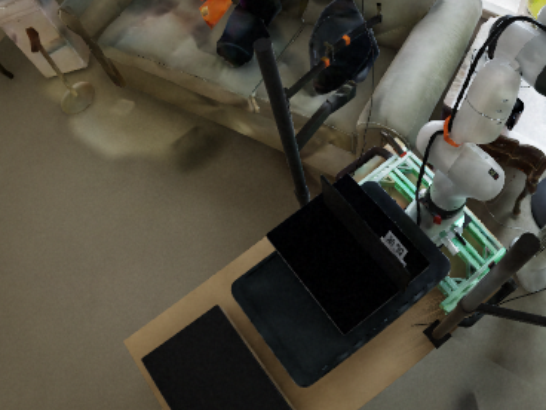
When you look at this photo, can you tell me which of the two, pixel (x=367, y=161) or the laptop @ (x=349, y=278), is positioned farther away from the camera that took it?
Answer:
Pixel (x=367, y=161).
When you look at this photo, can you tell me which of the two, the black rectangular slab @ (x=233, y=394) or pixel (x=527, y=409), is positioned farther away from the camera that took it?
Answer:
Pixel (x=527, y=409).
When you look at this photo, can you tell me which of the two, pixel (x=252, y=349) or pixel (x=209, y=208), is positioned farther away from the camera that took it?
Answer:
Pixel (x=209, y=208).
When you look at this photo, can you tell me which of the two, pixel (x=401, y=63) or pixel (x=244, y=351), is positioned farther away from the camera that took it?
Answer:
Pixel (x=401, y=63).
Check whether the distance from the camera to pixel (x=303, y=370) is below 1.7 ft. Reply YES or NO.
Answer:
NO.
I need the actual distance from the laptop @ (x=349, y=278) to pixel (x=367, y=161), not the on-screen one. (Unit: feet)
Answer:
1.7 ft.
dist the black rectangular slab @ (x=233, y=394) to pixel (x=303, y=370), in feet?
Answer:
0.8 ft.
